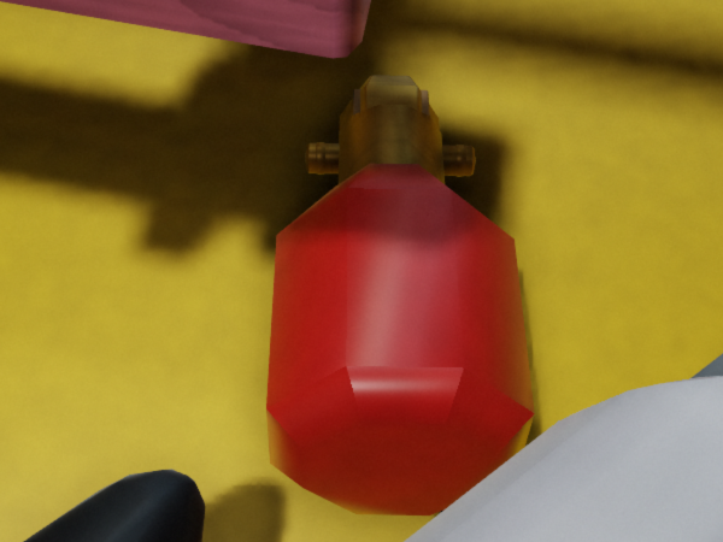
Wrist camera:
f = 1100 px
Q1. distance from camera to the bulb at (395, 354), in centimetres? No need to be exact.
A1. It's roughly 11 centimetres from the lens.

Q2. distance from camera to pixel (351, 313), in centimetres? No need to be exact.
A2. It's roughly 11 centimetres from the lens.

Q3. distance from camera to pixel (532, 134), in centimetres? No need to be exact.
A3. It's roughly 16 centimetres from the lens.

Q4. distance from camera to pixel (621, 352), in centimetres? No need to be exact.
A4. It's roughly 15 centimetres from the lens.

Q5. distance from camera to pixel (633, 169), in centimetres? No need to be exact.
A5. It's roughly 16 centimetres from the lens.

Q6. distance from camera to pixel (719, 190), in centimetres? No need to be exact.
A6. It's roughly 15 centimetres from the lens.

